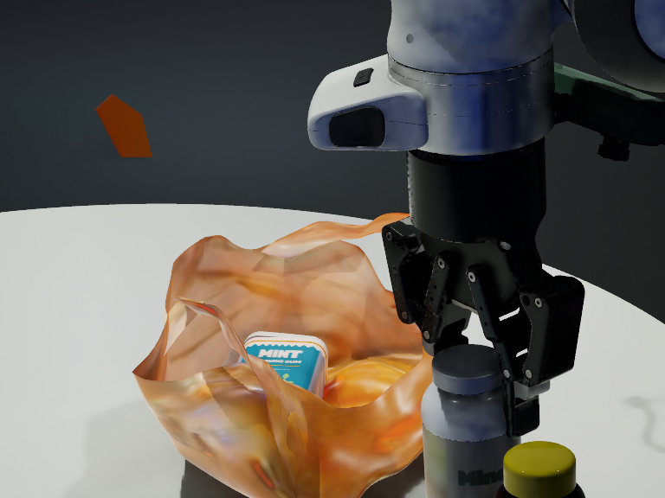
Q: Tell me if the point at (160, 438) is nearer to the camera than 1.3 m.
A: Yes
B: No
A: B
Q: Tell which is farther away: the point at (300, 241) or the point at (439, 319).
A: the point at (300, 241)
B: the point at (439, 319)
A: A
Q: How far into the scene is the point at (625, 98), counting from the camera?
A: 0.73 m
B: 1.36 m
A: B
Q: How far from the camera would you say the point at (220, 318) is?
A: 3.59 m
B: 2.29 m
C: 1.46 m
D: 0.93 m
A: C
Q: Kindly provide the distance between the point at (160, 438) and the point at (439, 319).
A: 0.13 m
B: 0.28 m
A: B
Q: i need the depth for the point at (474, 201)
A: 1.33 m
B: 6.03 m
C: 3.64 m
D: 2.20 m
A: A
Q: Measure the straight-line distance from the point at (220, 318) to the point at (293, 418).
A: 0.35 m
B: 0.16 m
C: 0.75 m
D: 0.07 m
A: D
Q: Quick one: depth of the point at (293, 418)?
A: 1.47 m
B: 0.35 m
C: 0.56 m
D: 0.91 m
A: A
